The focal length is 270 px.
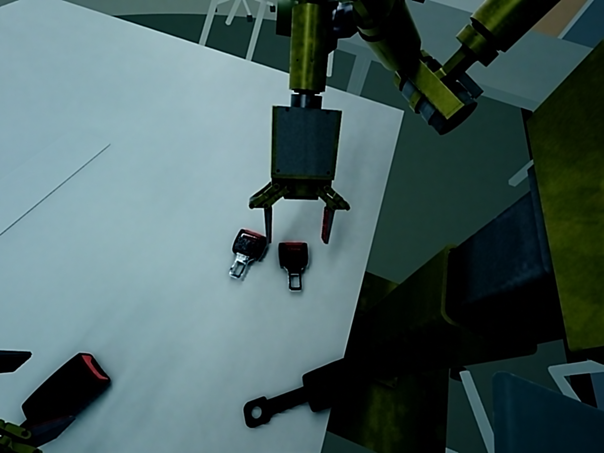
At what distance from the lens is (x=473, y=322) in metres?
0.39

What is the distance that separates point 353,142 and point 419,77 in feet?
0.73

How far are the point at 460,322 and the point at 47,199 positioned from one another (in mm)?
717

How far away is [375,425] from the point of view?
758 mm

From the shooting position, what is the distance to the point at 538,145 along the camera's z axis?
0.31 m

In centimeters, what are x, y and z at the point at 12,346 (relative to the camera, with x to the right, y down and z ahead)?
(-38.7, 16.0, 36.6)

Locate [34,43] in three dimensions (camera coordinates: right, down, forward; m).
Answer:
(-0.716, -0.490, 0.731)

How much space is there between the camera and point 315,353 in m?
0.41

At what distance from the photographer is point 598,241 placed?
0.20 meters

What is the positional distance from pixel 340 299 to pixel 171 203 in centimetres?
35.8

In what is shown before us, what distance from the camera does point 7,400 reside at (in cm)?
33.6

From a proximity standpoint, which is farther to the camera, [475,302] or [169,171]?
[169,171]

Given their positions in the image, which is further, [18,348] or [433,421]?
[433,421]

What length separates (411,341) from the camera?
0.51 metres

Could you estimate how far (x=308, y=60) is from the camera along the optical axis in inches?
12.90

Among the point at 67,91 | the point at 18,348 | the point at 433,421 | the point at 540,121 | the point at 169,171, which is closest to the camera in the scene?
the point at 540,121

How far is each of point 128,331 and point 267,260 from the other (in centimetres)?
22.8
